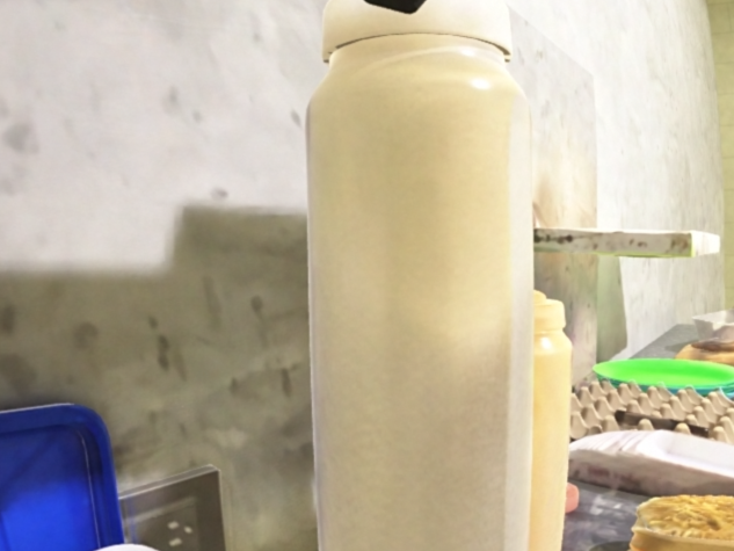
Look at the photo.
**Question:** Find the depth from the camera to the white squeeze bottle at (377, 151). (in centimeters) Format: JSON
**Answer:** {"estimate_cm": 15.8}

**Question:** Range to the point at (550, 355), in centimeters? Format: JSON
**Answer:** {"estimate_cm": 41.1}

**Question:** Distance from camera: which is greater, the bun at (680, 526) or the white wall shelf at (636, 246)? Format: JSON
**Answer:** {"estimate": "white wall shelf"}

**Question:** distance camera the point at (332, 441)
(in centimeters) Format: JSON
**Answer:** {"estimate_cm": 17.2}

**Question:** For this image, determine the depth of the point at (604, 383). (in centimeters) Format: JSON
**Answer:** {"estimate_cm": 103.2}

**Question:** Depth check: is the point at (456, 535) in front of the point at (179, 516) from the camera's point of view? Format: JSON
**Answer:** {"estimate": true}

